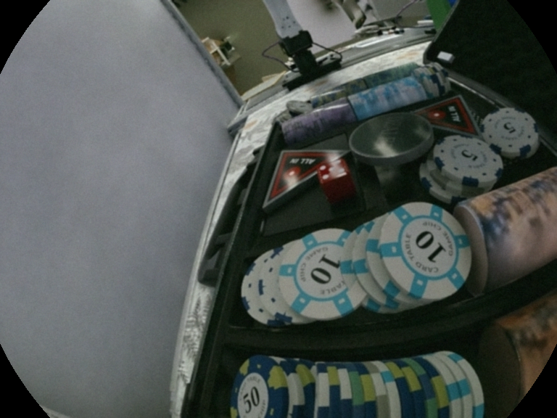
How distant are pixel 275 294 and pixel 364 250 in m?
0.04

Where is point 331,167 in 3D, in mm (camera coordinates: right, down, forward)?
(28, -22, 110)

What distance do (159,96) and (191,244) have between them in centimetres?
31.7

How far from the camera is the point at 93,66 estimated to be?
0.20 metres

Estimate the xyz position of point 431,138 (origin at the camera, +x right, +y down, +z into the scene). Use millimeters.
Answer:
(81, -37, 88)

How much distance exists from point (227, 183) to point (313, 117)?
0.18 metres

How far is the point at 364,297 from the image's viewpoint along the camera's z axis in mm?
67

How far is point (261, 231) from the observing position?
5.20 inches

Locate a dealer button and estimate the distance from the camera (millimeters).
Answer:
[400,141], 97 millimeters

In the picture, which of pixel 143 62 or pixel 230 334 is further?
pixel 143 62

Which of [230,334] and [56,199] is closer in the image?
[230,334]

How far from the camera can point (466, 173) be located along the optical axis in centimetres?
6.9

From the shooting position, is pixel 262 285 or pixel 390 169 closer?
pixel 262 285

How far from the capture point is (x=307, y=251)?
0.09 metres

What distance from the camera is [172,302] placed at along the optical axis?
233mm

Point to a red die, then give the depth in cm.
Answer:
(344, 186), 10.6 cm

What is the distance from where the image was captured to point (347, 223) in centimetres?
10.2

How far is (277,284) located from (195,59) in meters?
0.83

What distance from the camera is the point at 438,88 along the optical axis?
0.414 feet
